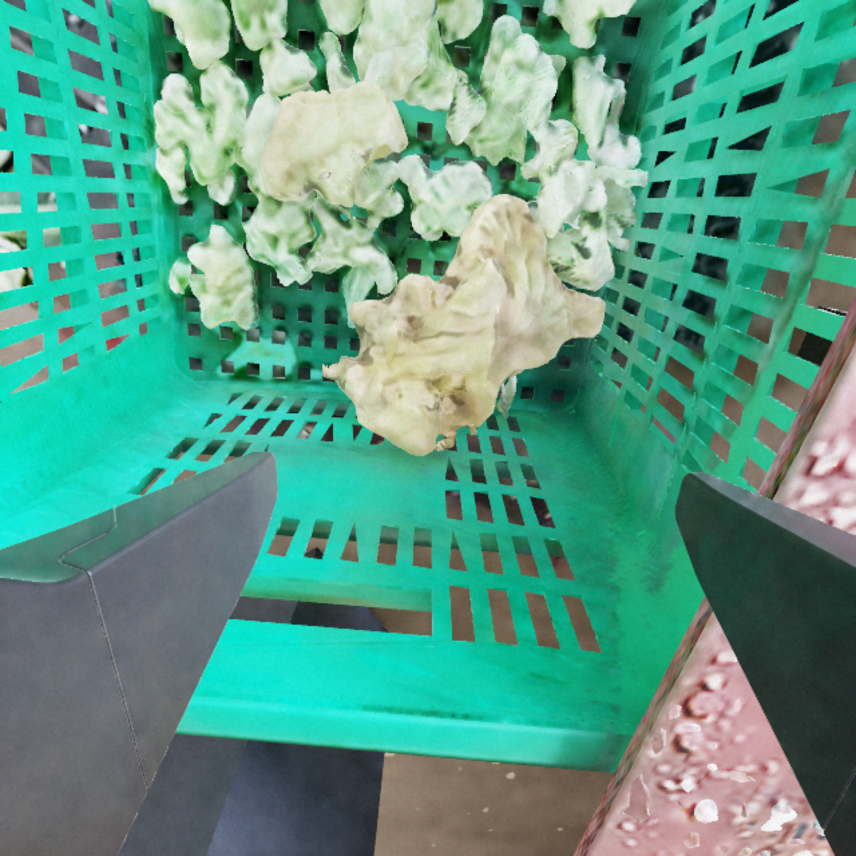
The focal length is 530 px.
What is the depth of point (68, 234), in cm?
29.2
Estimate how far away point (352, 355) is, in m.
0.413
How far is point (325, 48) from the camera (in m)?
0.319
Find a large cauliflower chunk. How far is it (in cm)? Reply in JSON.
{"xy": [403, 391], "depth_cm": 31.9}
